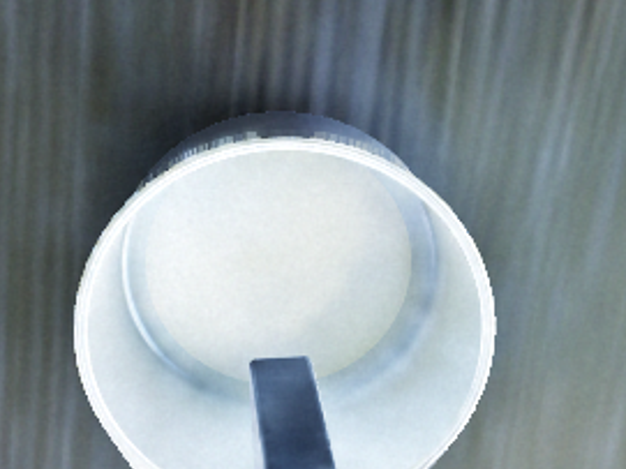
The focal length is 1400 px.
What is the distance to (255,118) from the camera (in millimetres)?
229

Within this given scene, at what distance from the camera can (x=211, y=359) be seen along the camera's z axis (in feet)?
0.825

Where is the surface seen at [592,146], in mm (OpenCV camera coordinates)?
(47, -15, 243)

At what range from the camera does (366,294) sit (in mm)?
248

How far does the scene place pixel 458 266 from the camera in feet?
0.748

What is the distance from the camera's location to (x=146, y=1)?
0.230m

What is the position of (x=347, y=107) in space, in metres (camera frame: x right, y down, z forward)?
(0.006, -0.022, 0.238)

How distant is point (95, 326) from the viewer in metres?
0.223

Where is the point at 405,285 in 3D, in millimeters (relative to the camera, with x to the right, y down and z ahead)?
(16, 9, 248)

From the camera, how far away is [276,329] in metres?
0.250

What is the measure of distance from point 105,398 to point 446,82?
78 mm

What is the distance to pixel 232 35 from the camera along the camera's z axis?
23.3cm

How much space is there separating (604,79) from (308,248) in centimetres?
5.7

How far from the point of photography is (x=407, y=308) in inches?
9.83
